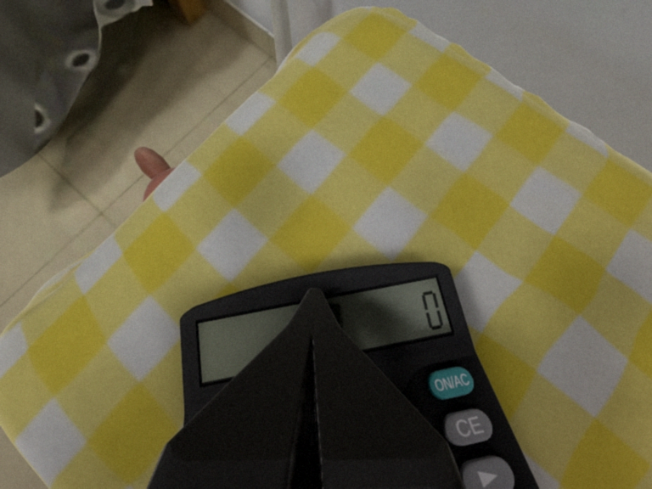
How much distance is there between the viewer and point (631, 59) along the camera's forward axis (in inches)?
14.33

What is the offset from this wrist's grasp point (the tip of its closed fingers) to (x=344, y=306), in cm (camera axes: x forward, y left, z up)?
(0.5, -1.2, -0.4)

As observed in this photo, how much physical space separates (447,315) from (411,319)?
16 millimetres

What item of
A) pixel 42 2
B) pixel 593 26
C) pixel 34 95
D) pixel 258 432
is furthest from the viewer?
pixel 34 95

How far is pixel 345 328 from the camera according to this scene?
11.9 cm

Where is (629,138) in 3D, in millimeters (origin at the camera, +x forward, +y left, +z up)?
(431, -460, 160)

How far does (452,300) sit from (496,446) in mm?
52

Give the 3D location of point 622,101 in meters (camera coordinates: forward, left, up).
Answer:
(0.402, -0.419, 0.202)

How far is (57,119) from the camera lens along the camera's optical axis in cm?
65.5

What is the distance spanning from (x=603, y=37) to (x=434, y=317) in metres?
0.494

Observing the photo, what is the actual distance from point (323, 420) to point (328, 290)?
75 millimetres

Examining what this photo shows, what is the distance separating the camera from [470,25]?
0.457 m

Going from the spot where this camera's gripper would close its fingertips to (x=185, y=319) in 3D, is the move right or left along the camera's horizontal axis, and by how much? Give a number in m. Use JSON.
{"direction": "left", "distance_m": 0.053}

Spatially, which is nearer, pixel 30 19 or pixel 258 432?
pixel 258 432

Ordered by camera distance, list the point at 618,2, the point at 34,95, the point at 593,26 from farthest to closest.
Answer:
the point at 34,95 > the point at 593,26 > the point at 618,2

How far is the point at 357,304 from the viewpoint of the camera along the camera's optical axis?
0.398 ft

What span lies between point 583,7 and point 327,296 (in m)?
0.511

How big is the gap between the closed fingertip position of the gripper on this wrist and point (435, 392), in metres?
0.057

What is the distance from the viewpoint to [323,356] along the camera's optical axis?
0.065 meters

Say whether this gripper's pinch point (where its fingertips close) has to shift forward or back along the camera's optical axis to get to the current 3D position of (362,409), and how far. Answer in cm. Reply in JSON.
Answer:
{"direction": "back", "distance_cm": 6.8}

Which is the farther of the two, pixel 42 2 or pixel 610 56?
pixel 42 2

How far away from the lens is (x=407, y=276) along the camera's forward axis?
0.406 feet

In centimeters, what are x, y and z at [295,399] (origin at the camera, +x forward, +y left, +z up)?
(5.1, 0.5, -2.8)

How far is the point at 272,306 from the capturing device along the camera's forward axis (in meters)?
0.120

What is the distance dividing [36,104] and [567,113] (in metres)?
1.044

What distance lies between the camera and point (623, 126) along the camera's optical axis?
42.5 centimetres

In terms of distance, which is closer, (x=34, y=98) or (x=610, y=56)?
(x=610, y=56)
